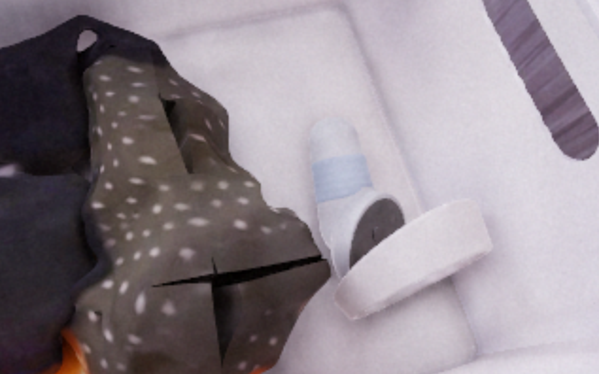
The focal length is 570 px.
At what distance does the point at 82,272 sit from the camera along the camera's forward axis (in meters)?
0.286

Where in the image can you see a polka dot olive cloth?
(186, 204)

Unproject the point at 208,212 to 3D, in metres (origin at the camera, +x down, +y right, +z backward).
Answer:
(0.011, -0.042, -0.257)

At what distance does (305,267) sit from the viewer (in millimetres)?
261

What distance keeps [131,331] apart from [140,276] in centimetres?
2.5

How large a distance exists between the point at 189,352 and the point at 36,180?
0.451 feet

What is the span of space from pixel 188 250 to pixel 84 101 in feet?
0.410

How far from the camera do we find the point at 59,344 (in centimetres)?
28.4

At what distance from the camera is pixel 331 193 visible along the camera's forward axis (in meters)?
0.348

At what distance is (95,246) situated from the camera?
0.294 m

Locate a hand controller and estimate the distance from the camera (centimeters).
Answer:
[356, 221], 32.5 centimeters

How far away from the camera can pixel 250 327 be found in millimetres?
256

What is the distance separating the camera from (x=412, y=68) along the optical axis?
0.368m

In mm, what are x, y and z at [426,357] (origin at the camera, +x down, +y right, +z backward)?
(103, 75, -360)

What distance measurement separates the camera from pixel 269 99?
396mm
